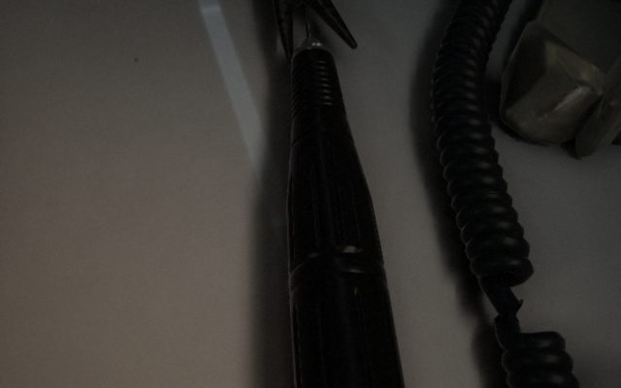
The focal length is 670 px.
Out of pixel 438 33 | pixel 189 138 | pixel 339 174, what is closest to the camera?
pixel 339 174

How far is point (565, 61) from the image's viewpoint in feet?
0.569

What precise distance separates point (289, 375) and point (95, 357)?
0.045 m

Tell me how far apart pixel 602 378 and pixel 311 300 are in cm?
7.2

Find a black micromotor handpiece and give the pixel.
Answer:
[327,301]

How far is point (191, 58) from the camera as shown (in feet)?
0.672

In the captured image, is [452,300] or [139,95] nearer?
[452,300]

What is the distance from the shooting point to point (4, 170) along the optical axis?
0.182 meters

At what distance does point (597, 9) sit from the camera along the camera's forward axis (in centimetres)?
20.9

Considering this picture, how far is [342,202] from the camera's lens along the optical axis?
15.4cm

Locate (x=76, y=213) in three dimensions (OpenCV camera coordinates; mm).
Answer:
(-62, 5, 175)

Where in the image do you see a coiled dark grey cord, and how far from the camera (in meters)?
[466,137], 0.174 meters

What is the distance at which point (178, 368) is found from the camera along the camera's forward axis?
0.154 metres

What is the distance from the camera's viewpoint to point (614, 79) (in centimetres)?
17.0

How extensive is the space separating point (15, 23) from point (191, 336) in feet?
0.397

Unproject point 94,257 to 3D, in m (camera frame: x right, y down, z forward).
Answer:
(-0.055, 0.016, 0.169)

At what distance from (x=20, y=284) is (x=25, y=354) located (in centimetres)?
1.8

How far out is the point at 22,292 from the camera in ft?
0.536

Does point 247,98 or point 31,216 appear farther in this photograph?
point 247,98
